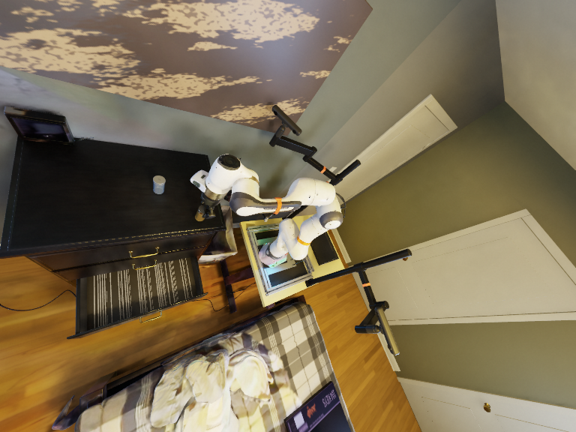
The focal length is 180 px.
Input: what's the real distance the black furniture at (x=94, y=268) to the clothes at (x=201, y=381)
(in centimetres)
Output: 75.6 centimeters
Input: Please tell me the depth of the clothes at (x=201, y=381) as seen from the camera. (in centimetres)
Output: 93.8 centimeters
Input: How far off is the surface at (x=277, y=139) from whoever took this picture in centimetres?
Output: 93.9 centimeters
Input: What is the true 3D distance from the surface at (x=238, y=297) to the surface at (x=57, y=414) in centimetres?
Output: 125.9 centimeters
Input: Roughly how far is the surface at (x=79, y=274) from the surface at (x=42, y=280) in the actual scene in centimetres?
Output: 91.9 centimeters
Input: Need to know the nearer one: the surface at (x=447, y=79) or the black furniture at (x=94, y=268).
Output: the black furniture at (x=94, y=268)
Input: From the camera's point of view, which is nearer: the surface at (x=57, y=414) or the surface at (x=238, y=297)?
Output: the surface at (x=57, y=414)
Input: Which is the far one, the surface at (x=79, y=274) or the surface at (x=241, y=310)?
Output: the surface at (x=241, y=310)
